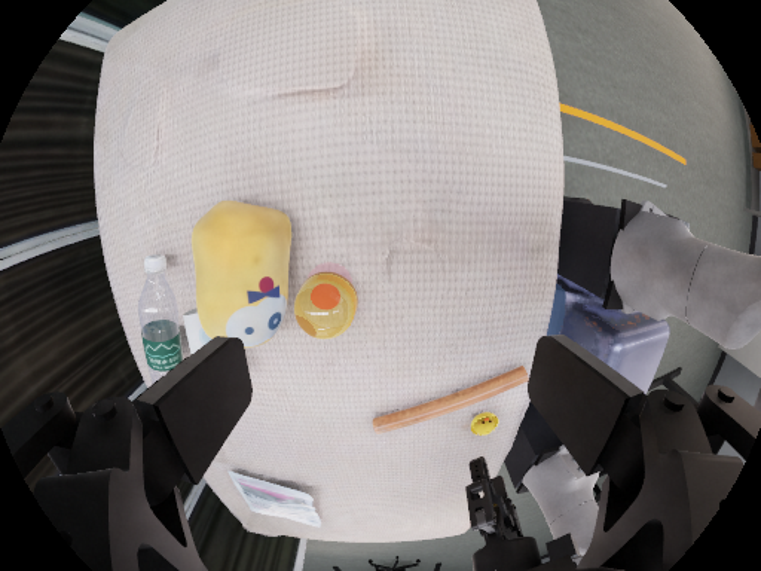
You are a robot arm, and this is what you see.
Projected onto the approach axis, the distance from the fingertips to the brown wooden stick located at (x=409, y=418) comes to 244 mm.
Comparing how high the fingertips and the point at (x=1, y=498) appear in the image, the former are higher.
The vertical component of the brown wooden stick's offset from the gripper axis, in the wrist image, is 225 mm down.
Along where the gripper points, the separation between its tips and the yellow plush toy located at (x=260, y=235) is 188 mm.
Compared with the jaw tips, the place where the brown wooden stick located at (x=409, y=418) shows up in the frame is lower.
